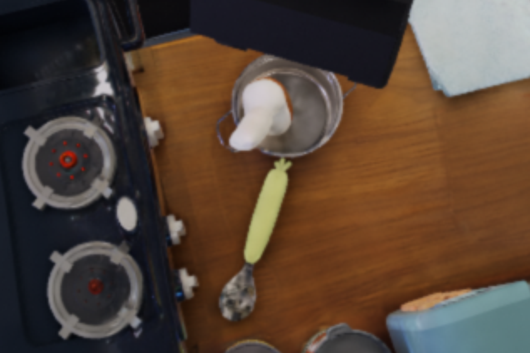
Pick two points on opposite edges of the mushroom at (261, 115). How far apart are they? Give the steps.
True span ~ 4.4 cm
Edges: (244, 110), (290, 124)
Apparent span = sqrt((290 - 244)**2 + (124 - 110)**2) = 48 px
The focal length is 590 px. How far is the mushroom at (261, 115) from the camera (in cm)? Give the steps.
Distance from the camera = focal length * true span / apparent span = 590 * 4.4 / 48 = 54.1 cm
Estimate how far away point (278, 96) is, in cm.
51.6
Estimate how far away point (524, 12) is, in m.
0.550
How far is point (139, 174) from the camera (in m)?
0.516
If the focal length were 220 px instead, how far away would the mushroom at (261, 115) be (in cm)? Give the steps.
Distance from the camera = focal length * true span / apparent span = 220 * 4.4 / 48 = 20.2 cm
